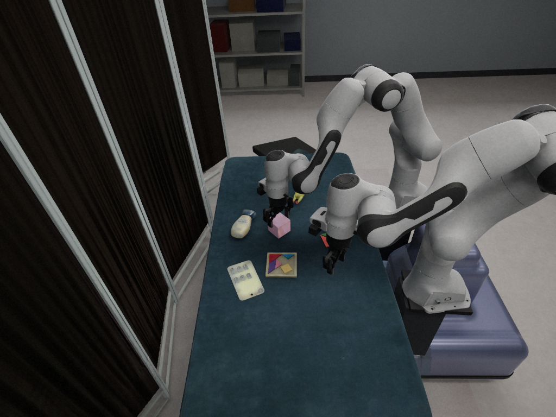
Q1. What depth does the camera see the surface at (198, 224) at? No need to be exact.
A1. 2.2 m.

Q2. If I'm looking through this camera, how far away is the cream bottle at (237, 228)? No need to be exact.
A2. 1.5 m.

Q3. depth of the cream card at (244, 276)
No need to be exact.
A3. 1.3 m.

Q4. For my depth test, please say which of the surface at (237, 339) and the surface at (417, 185) is the farther object.
A4. The surface at (417, 185).

Q5. From where this photo was taken, how far away is the surface at (122, 234)? No need to be exact.
A5. 1.4 m.

Q6. When you look at this picture and think about how far things are from the camera, which would you say is nearer, the surface at (75, 312) or the surface at (150, 385)?
A6. The surface at (75, 312).

Q7. depth of the surface at (159, 31)
No need to be exact.
A7. 1.6 m.

